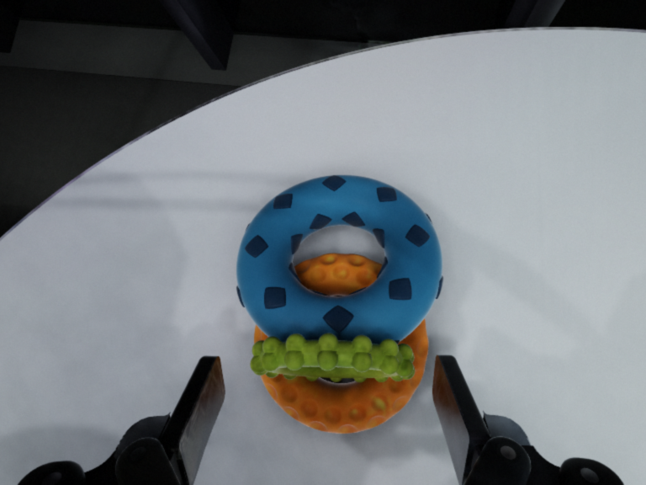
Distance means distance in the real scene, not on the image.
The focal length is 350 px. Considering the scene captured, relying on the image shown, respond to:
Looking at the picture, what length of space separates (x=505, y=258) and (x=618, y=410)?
0.090 meters

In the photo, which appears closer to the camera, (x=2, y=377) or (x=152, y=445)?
(x=152, y=445)

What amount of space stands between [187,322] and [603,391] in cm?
22.3

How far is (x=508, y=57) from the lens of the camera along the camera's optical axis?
0.661 feet

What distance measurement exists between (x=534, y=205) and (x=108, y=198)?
252mm

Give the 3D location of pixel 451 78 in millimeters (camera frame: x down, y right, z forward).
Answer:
(-96, 76, 205)

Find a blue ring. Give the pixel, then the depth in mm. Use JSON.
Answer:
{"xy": [399, 299], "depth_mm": 139}

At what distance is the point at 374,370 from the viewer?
157mm

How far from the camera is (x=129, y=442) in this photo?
0.108 m

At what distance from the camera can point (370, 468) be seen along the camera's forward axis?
18.2cm

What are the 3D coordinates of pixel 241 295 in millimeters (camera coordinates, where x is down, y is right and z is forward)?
(23, -35, 157)

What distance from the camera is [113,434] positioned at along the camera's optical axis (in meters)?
0.205

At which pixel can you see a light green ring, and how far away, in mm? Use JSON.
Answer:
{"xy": [290, 355], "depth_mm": 121}

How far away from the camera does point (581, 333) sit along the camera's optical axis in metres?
0.175

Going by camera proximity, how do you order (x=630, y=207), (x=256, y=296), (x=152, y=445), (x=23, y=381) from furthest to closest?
(x=23, y=381)
(x=630, y=207)
(x=256, y=296)
(x=152, y=445)

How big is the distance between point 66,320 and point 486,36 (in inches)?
11.89

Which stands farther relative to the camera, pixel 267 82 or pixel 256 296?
pixel 267 82

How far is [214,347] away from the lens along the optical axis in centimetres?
20.3

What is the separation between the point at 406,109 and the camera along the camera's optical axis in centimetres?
20.6
